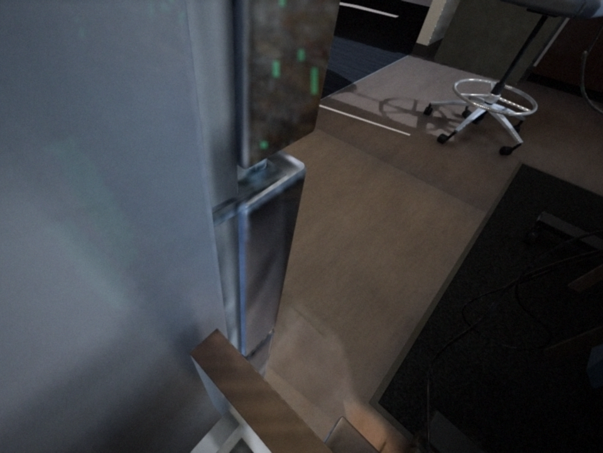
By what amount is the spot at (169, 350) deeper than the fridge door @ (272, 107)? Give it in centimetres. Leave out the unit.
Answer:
4.5
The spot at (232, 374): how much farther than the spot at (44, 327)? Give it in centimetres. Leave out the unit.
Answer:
6.0
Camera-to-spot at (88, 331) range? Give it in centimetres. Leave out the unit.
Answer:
9.7
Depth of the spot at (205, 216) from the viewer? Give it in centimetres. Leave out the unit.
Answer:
11.5
